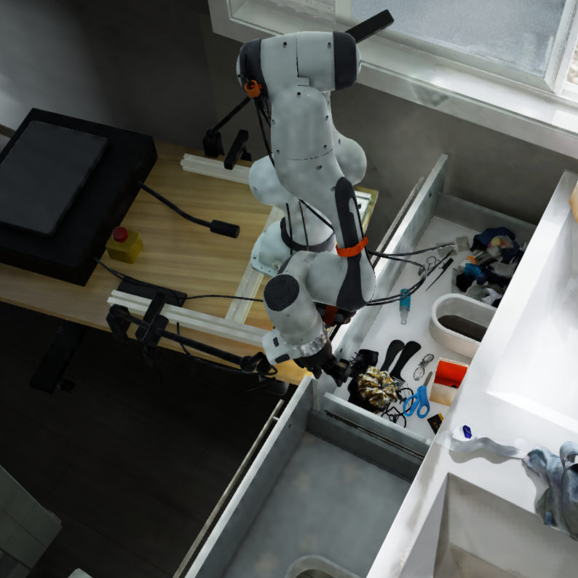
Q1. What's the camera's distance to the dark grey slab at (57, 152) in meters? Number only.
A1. 2.13

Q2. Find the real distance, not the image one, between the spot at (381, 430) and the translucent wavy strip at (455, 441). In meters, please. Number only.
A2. 0.30

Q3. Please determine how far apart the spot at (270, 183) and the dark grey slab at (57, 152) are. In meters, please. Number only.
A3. 0.77

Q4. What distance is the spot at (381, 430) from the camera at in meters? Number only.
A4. 1.85

